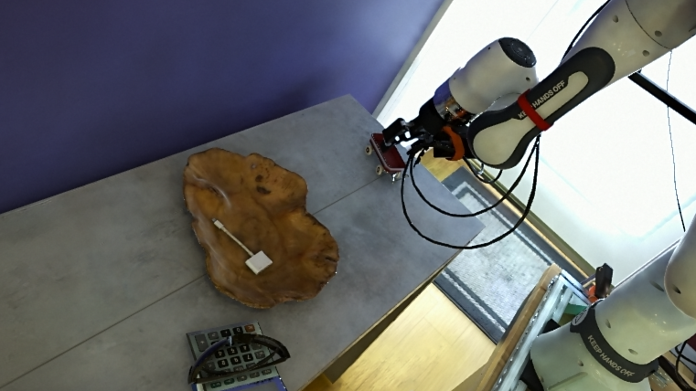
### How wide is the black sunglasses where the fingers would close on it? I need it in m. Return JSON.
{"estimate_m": 0.048}

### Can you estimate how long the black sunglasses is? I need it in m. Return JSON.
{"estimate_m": 0.117}

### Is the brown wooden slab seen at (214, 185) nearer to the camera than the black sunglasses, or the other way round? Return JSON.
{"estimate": "black sunglasses"}

